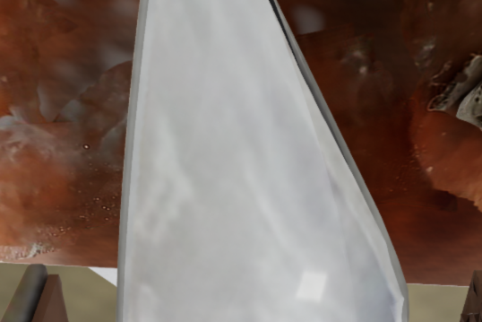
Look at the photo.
The left/right displacement of pixel (126,166) relative to the tool tip is 1 inch to the left.
The camera is separated from pixel (176,106) by 5 inches.
Pixel (126,166) sits 5 inches from the camera.
To grasp pixel (176,106), the jaws have to slide left.
